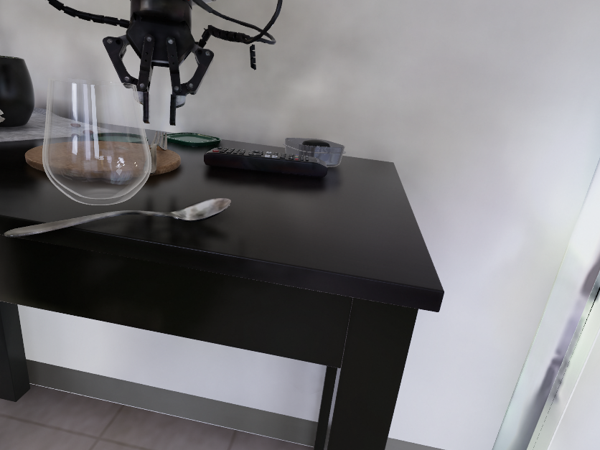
### From where this photo was taken, how far away is the dark green rectangular lid at (199,139)? Round it.
0.74 m

### Need to know the nearer one: point (306,158) or the silver spoon at (199,213).
the silver spoon at (199,213)

### Can you tell how far the black remote control at (240,160) is from the camera? Round it.
0.55 m

